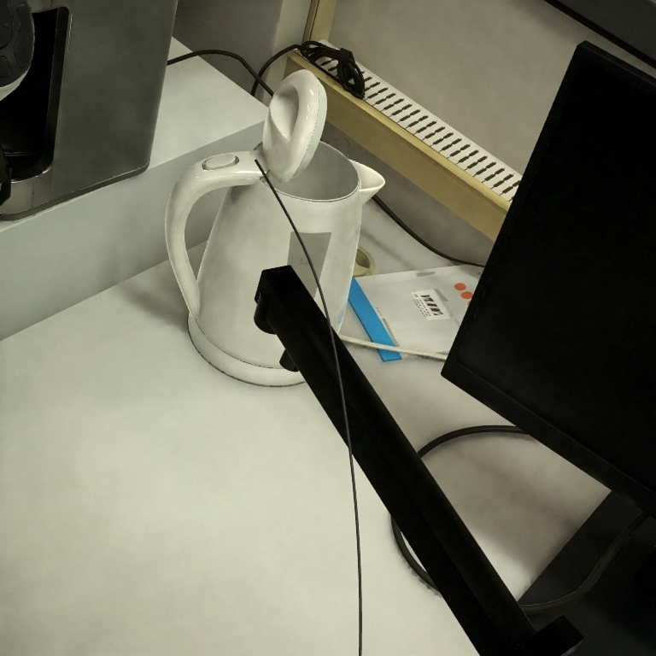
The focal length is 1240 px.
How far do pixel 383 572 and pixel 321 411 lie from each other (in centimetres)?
19.9

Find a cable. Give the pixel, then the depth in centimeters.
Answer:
(570, 600), 109.9 centimeters

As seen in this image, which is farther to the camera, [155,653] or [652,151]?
[155,653]

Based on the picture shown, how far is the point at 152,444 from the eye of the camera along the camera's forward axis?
1.19 metres

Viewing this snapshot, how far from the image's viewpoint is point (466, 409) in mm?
1327

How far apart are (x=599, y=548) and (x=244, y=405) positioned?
1.238 feet

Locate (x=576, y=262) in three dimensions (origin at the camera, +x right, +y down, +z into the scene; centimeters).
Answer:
(19.1, -5.0, 95.4)

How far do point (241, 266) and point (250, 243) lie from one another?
2.9 cm

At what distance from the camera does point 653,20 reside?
1208 mm

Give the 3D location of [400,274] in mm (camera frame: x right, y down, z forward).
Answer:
(85, -63, 1457)

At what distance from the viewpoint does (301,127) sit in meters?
1.11

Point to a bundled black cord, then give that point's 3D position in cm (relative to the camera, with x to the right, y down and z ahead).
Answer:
[347, 70], at (2.2, -30.0, 144.6)

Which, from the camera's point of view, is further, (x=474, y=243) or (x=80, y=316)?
(x=474, y=243)

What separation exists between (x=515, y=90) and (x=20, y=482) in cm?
67.6

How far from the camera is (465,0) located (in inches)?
53.72

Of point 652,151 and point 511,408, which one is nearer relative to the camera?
point 652,151

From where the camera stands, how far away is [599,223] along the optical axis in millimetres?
926

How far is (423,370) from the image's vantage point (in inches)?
53.36

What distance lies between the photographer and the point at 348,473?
122.5 cm
